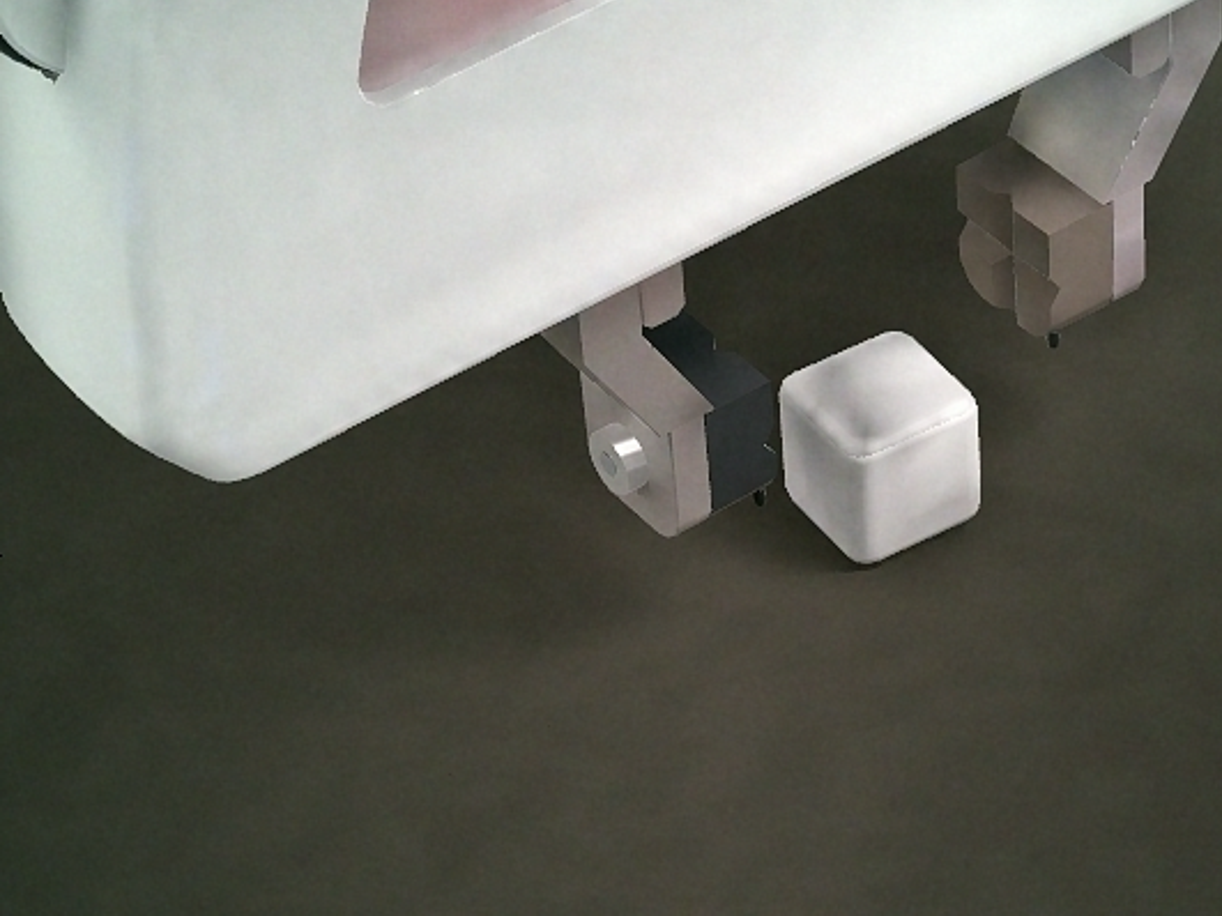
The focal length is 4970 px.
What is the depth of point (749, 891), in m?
0.551
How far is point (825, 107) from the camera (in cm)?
53.1
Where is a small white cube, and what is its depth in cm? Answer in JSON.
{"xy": [859, 461], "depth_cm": 57.9}
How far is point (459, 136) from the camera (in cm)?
50.1
